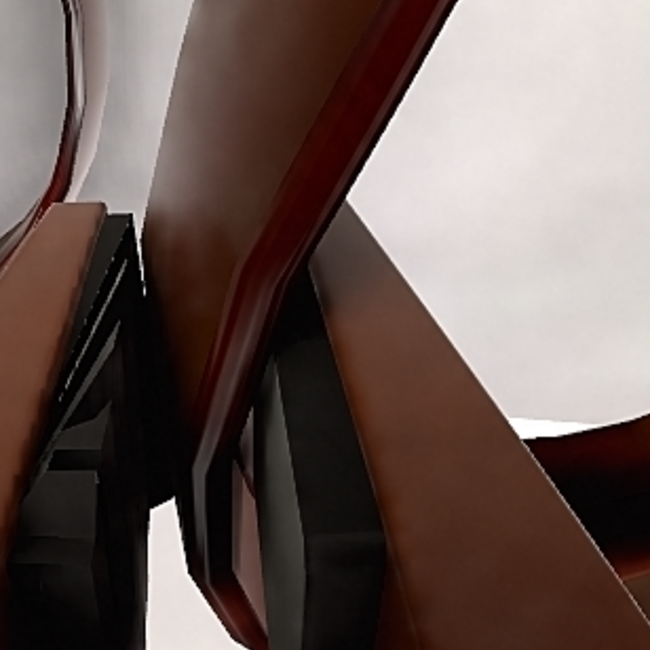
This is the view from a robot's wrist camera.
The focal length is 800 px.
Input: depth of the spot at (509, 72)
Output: Approximately 180 millimeters.
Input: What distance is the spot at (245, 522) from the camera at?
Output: Roughly 69 millimeters.
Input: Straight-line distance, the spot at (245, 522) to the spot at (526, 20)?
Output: Around 146 millimeters.
